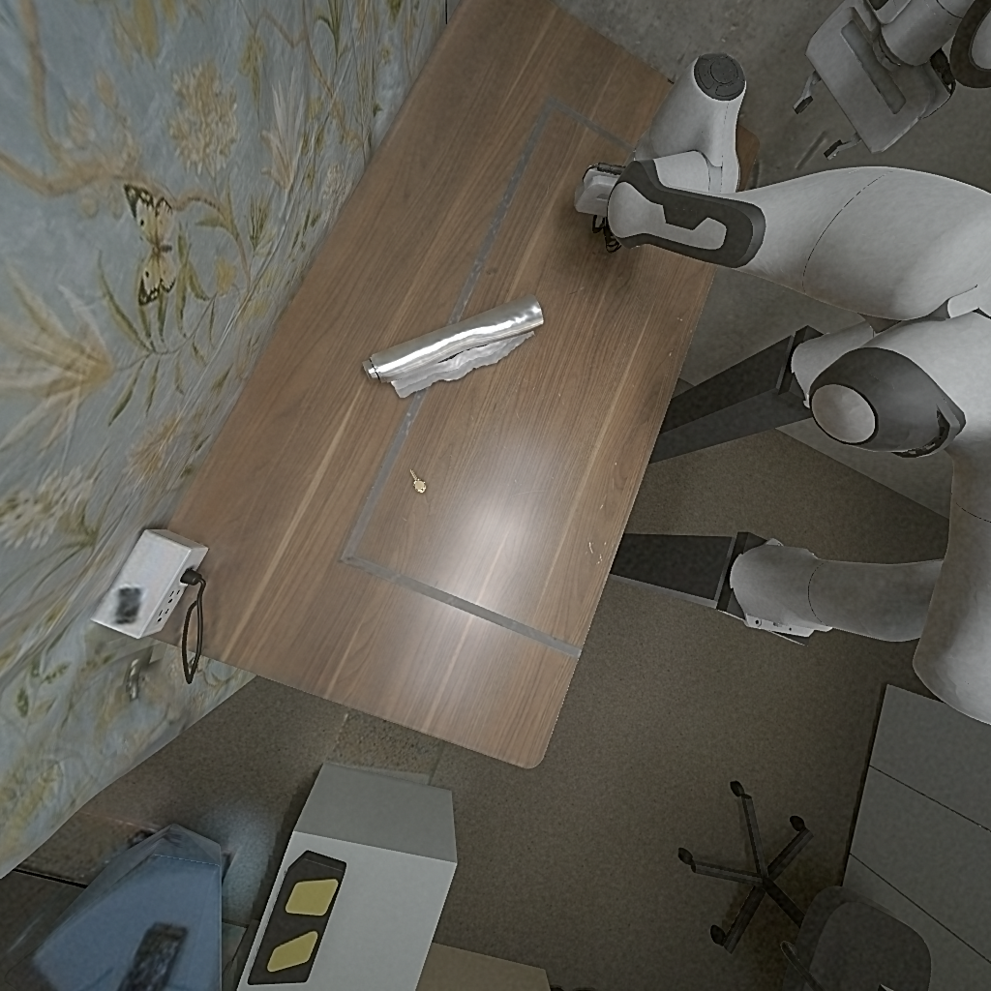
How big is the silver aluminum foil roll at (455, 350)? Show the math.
Physical span ~ 33.1 cm
Edges: (374, 382), (542, 317)
Apparent span = sqrt((542 - 374)**2 + (382 - 317)**2) = 180 px
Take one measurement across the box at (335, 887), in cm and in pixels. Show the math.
Physical span ~ 50.2 cm
Edges: (279, 869), (438, 922)
Apparent span = sqrt((438 - 279)**2 + (922 - 869)**2) = 168 px
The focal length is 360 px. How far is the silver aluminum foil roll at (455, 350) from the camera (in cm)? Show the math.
Depth = focal length * physical span / apparent span = 360 * 33.1 / 180 = 66.2 cm
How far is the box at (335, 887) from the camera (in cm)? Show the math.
Depth = focal length * physical span / apparent span = 360 * 50.2 / 168 = 107.6 cm
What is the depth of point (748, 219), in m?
0.386
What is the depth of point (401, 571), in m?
0.629
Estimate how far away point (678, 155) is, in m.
0.490
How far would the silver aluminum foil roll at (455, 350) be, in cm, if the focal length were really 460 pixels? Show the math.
Depth = focal length * physical span / apparent span = 460 * 33.1 / 180 = 84.6 cm
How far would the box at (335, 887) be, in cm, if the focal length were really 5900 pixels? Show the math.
Depth = focal length * physical span / apparent span = 5900 * 50.2 / 168 = 1763.0 cm
